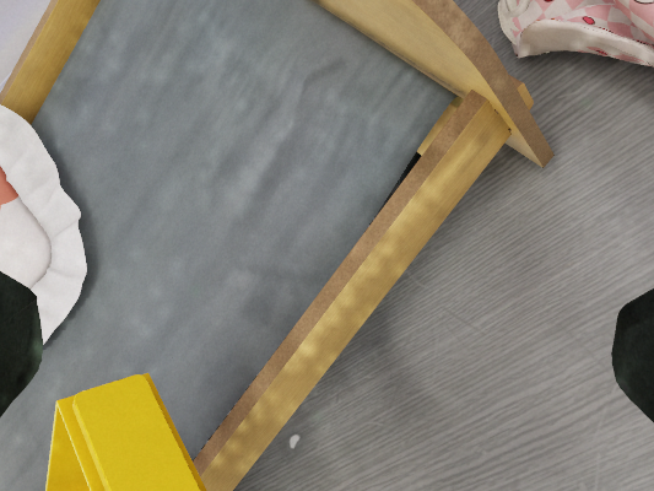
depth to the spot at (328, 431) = 16 inches
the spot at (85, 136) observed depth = 18 inches
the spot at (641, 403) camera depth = 3 inches
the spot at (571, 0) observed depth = 14 inches
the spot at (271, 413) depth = 13 inches
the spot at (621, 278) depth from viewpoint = 13 inches
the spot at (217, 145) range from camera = 15 inches
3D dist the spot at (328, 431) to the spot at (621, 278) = 8 inches
